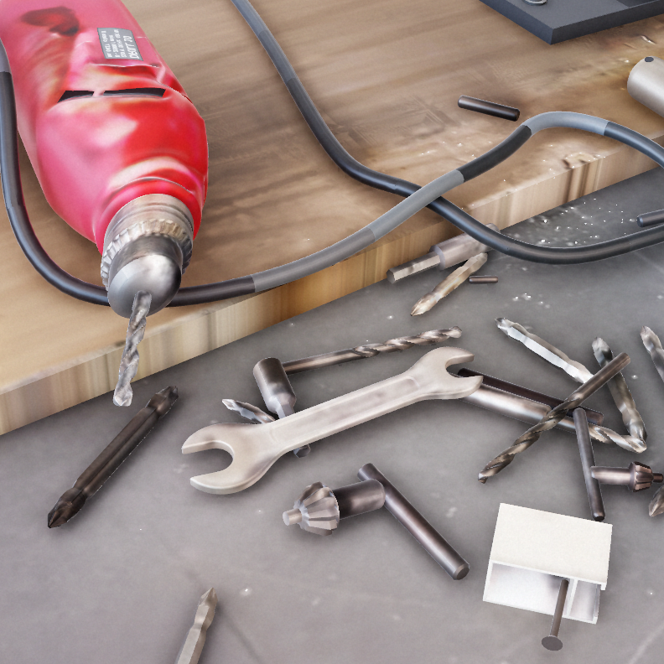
- Depth reading at the red electric drill at (111, 187)?
A. 42.0 inches B. 21.7 inches
- B.
- For this image, determine the depth of the grey drill cord at (265, 280).
A. 10.7 inches B. 22.4 inches
- B.
- Are the camera and the dark chuck key at (374, 486) separated by more than 8 inches?
A. No B. Yes
- B.
- Compared with the spot at (415, 141), is the small white block at (536, 559) farther from the camera?
A. No B. Yes
- A.
- Distance of the grey drill cord at (265, 280) relative to the dark chuck key at (374, 486)?
A. 20.2 inches B. 4.7 inches C. 9.8 inches
- B.
